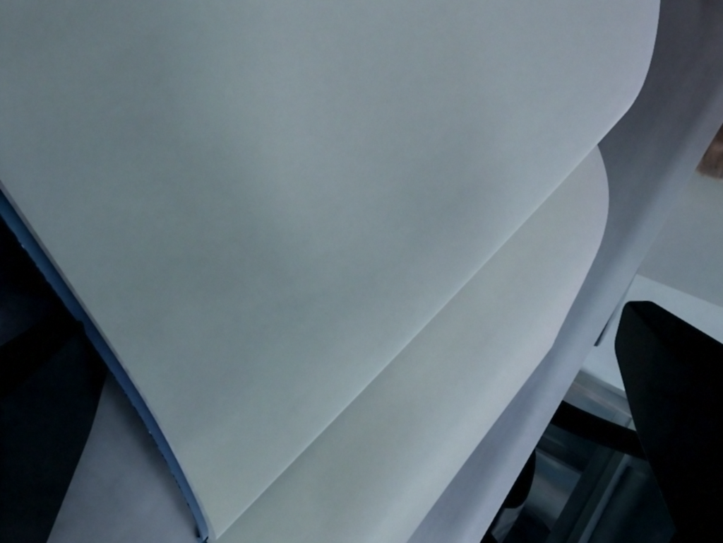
Q1. Checking: how far is point (716,343) from my camera right now? Tell me briefly.
A1. Depth: 96 millimetres.

Q2. Is point (79,210) more remote from the camera than point (488,129)? Reply YES or NO.
A2. NO.

Q3. I want to know how far point (50,518) is from the camera. Tell me briefly.
A3. Its depth is about 97 millimetres.

